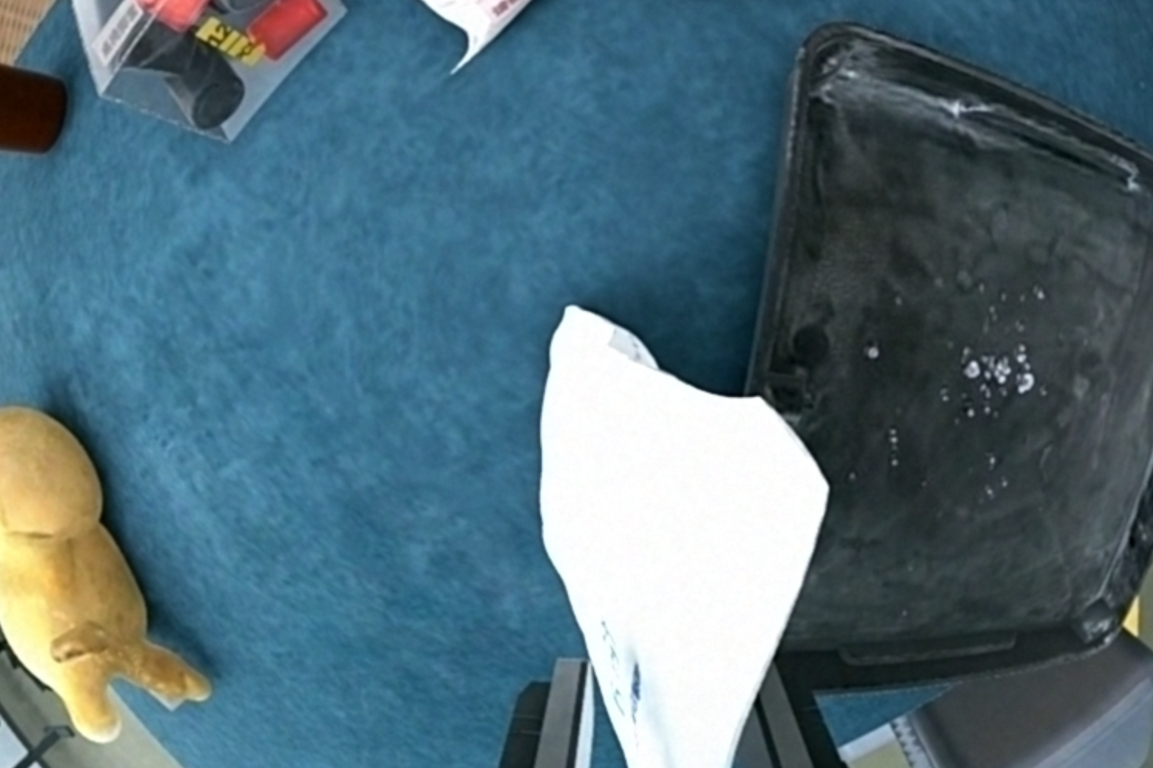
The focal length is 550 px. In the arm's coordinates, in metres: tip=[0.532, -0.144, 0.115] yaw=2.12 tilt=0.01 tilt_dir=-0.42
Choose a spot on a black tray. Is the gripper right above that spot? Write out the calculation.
Black tray: pixel (949, 273)
Where the gripper would land: (649, 475)
Offset right in the image ≈ 0.130 m
Offset up in the image ≈ 0.086 m
Image right, in the arm's axes = (cos(yaw), sin(yaw)) = (cos(2.12), sin(2.12)) = (-0.522, 0.853)
Image up, in the arm's axes = (-sin(yaw), cos(yaw)) = (-0.853, -0.522)
Move = offset right × image right + offset up × image up = 0.130 × (-0.522, 0.853) + 0.086 × (-0.853, -0.522) = (-0.141, 0.066) m
Goal = tip + move = (0.532, -0.144) + (-0.141, 0.066) = (0.391, -0.078) m
Length of the move = √((-0.141)² + 0.066²) = 0.156 m
Lined up (within 0.02 m)? 0.156 ≥ 0.02, so no
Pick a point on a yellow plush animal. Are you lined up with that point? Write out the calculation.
Yellow plush animal: pixel (70, 571)
Where the gripper would land: (649, 475)
Offset right in the image ≈ -0.343 m
Offset up in the image ≈ -0.083 m
Image right, in the arm's axes = (cos(yaw), sin(yaw)) = (cos(2.12), sin(2.12)) = (-0.522, 0.853)
Image up, in the arm's axes = (-sin(yaw), cos(yaw)) = (-0.853, -0.522)
Move = offset right × image right + offset up × image up = -0.343 × (-0.522, 0.853) + (-0.083) × (-0.853, -0.522) = (0.250, -0.249) m
Goal = tip + move = (0.532, -0.144) + (0.250, -0.249) = (0.782, -0.393) m
Length of the move = √(0.250² + (-0.249)²) = 0.353 m
Lined up (within 0.02 m)? 0.353 ≥ 0.02, so no
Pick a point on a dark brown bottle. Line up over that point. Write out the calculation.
Dark brown bottle: pixel (36, 136)
Where the gripper would land: (649, 475)
Offset right in the image ≈ -0.375 m
Offset up in the image ≈ 0.179 m
Image right, in the arm's axes = (cos(yaw), sin(yaw)) = (cos(2.12), sin(2.12)) = (-0.522, 0.853)
Image up, in the arm's axes = (-sin(yaw), cos(yaw)) = (-0.853, -0.522)
Move = offset right × image right + offset up × image up = -0.375 × (-0.522, 0.853) + 0.179 × (-0.853, -0.522) = (0.043, -0.413) m
Goal = tip + move = (0.532, -0.144) + (0.043, -0.413) = (0.575, -0.557) m
Length of the move = √(0.043² + (-0.413)²) = 0.415 m
Lined up before the move (within 0.02 m)? 0.415 ≥ 0.02, so no
